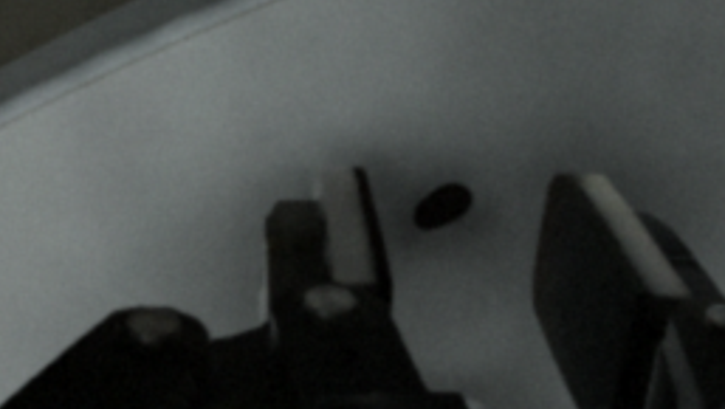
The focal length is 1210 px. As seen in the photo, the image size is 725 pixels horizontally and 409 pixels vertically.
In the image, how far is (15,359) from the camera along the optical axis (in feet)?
0.617

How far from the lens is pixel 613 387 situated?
0.143 meters

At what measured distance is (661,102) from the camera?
18.0 centimetres

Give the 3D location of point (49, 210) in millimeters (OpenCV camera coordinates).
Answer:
(-47, 1, 177)

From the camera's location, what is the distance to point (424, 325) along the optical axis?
0.192m

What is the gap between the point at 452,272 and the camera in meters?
0.188

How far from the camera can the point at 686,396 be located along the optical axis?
0.400ft

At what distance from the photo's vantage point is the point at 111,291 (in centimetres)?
18.4

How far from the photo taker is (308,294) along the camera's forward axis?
4.93 inches

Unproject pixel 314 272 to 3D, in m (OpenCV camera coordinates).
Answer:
(-0.006, 0.008, 0.144)

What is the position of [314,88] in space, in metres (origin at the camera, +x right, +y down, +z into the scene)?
(-0.007, -0.016, 0.173)

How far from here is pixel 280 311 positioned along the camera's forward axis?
0.124 m
